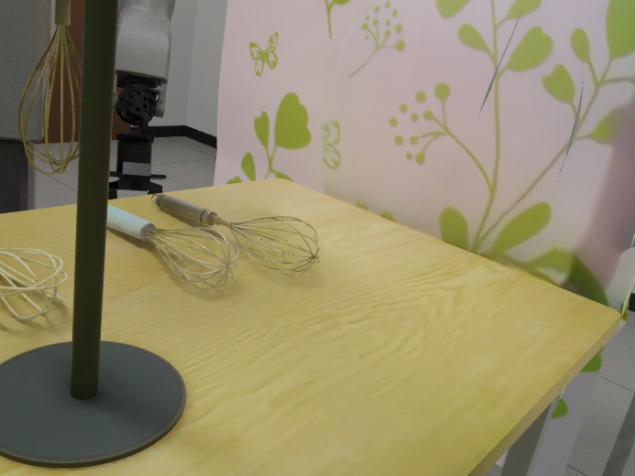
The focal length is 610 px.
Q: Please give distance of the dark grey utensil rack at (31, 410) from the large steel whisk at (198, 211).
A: 395 millimetres
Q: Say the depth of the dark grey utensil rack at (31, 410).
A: 411 millimetres
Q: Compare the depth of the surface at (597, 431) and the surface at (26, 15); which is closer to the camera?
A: the surface at (26, 15)
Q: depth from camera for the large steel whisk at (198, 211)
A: 775 millimetres
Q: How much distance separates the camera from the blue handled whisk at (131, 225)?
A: 701 millimetres
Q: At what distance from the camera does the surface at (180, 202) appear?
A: 801 millimetres
